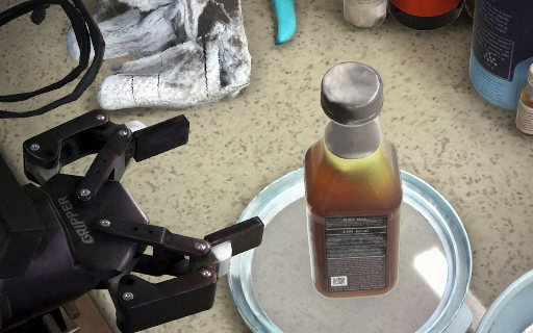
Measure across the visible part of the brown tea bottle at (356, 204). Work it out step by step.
True size ~ 6.7 cm
Endpoints: (306, 208), (402, 201)
Size in pixels = sqrt((402 - 306)**2 + (208 - 201)**2) = 96 px
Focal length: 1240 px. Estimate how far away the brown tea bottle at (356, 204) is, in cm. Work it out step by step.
Distance from the camera = focal length * true size / size in pixels = 1240 * 6.7 / 96 = 86.5 cm
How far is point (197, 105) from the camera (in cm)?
106.9
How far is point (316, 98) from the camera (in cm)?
106.8
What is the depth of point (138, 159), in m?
0.787
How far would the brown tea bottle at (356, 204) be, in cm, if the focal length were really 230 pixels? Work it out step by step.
Distance from the camera = focal length * true size / size in pixels = 230 * 6.7 / 96 = 16.1 cm
